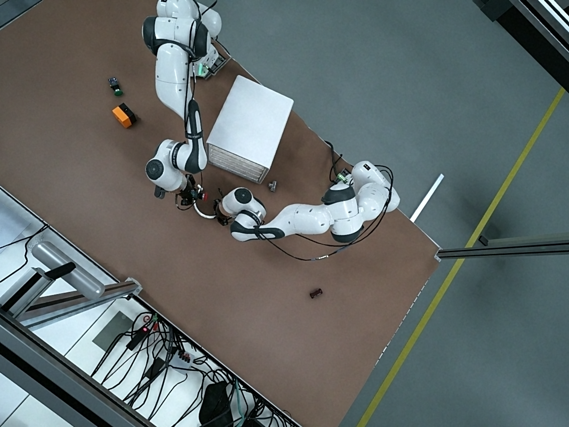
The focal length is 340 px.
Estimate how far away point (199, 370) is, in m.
1.507
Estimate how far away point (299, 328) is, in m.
1.675
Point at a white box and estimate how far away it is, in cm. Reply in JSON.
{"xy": [245, 118], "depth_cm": 146.0}
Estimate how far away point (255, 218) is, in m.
1.374
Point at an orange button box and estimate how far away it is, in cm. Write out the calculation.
Position in the image: (119, 113)
Edge pixels: (118, 106), (131, 124)
Apparent size = √((131 - 118)² + (124 - 106)²) = 22 px
Real size ≈ 9.8 cm
Depth = focal length · real size / apparent size = 340 · 9.8 / 22 = 151.5 cm
